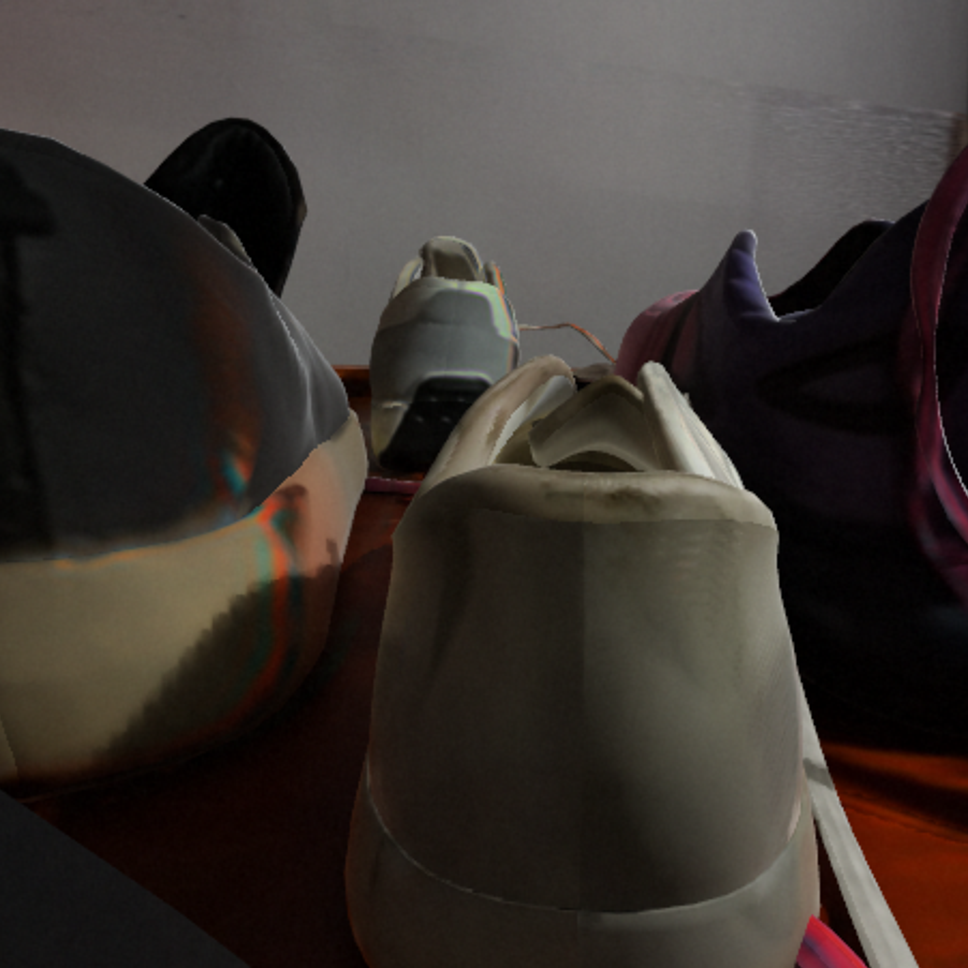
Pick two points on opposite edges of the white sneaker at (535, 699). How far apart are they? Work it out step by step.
Physical size ~ 5.2 cm
Opposite edges: (373, 689), (802, 717)
Size in the image = sqrt((802 - 373)**2 + (717 - 689)**2) = 430 px
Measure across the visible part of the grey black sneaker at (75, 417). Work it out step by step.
Physical size ~ 10.6 cm
Opposite edges: (49, 797), (94, 158)
Size in the image = sqrt((94 - 49)**2 + (797 - 158)**2) = 641 px
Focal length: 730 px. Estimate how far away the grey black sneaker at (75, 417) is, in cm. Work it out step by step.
Depth = focal length * physical size / size in the image = 730 * 10.6 / 641 = 12.1 cm
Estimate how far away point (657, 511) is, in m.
0.072
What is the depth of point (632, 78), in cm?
59.6
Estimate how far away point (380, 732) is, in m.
0.090
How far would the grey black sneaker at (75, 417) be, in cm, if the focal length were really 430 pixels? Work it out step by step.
Depth = focal length * physical size / size in the image = 430 * 10.6 / 641 = 7.1 cm
